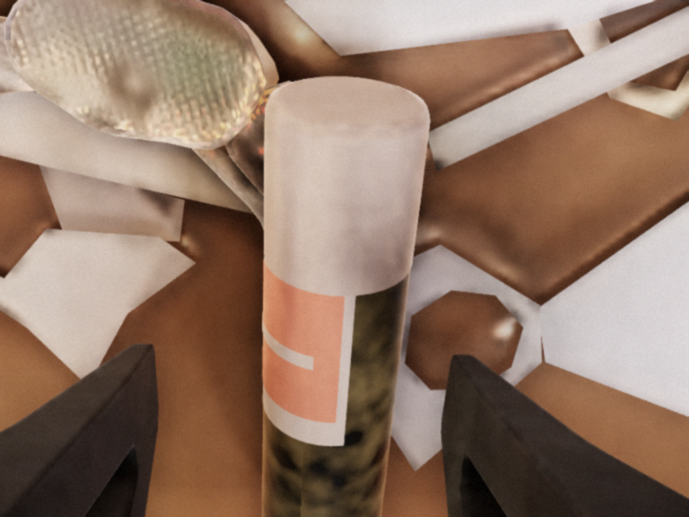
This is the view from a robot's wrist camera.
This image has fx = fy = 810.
How far off is the paper offcut located at column 76, row 303 from whoever took this picture?
[A] 12 centimeters
[B] 6 centimeters
[C] 3 centimeters
[D] 2 centimeters
[A]
What's the depth of the glue stick located at column 312, row 328 in this frame?
[A] 2 centimeters
[B] 9 centimeters
[C] 4 centimeters
[D] 6 centimeters
[B]
Estimate how far from the lens pixel column 472, row 204 is.
[A] 7 centimeters
[B] 12 centimeters
[B]
